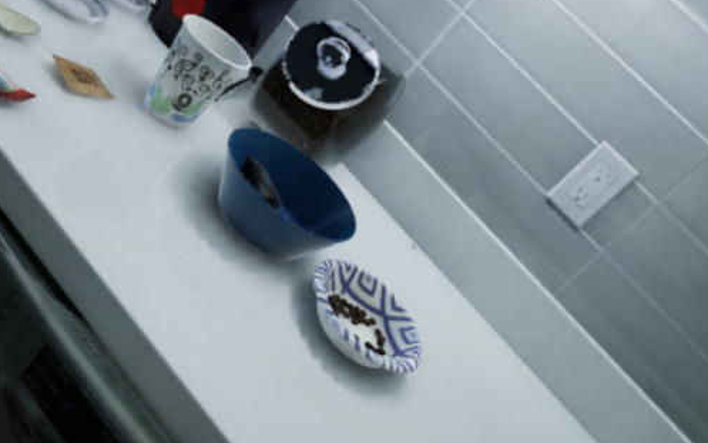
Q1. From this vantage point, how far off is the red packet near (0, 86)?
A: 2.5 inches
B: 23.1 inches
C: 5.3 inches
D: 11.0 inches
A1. B

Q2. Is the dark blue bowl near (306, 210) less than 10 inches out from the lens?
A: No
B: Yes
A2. A

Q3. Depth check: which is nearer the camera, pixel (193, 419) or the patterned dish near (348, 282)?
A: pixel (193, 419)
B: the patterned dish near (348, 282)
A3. A

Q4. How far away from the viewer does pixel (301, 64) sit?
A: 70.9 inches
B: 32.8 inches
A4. B

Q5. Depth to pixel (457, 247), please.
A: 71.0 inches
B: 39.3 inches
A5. B

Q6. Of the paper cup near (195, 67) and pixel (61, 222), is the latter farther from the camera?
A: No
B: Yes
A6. A

